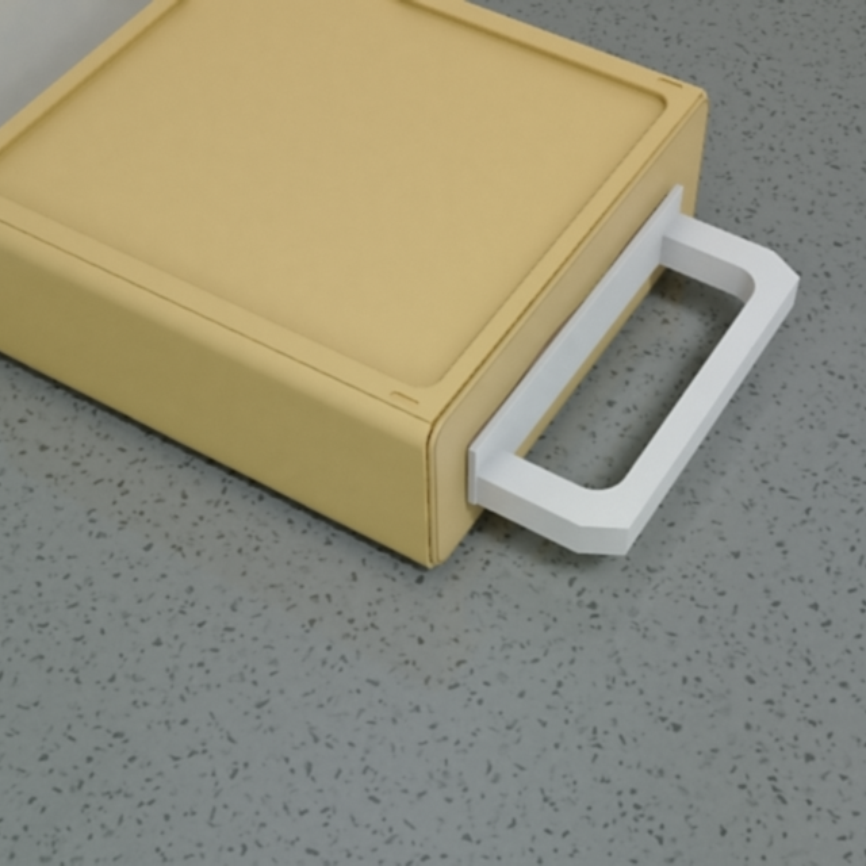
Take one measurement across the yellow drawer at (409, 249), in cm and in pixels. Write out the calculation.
Physical size ≈ 27.2 cm
Endpoints: (63, 75), (723, 408)
Size in pixels = sqrt((723 - 63)^2 + (408 - 75)^2) = 739 px
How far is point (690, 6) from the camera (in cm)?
78.3
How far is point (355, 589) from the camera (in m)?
0.574
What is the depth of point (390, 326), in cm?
54.8
